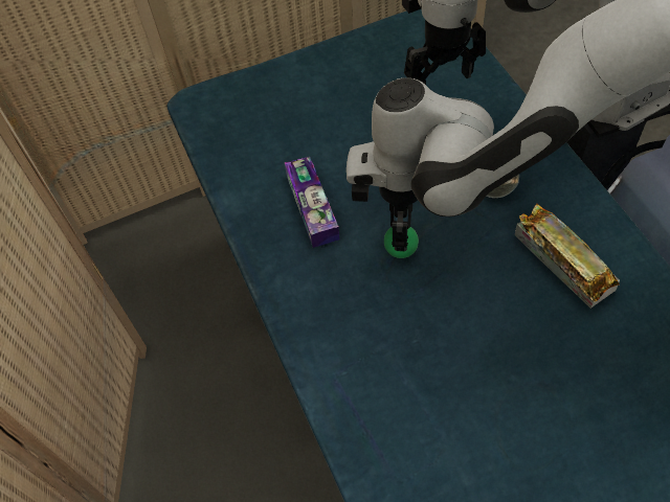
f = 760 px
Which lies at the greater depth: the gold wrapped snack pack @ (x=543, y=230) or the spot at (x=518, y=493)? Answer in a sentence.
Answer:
I think the gold wrapped snack pack @ (x=543, y=230).
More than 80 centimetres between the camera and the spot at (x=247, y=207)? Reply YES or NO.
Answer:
YES
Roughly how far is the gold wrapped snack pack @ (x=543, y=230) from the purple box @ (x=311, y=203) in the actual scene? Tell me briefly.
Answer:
43 centimetres or so.
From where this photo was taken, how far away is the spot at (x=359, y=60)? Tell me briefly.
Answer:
Maybe 171 centimetres.
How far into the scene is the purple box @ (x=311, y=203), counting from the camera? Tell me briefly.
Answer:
About 144 centimetres.
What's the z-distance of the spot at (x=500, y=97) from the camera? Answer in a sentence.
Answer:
I'd estimate 162 centimetres.
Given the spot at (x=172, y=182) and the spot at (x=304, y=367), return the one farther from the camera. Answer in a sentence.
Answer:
The spot at (x=172, y=182) is farther.
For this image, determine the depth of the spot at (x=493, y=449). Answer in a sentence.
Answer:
That's 121 centimetres.
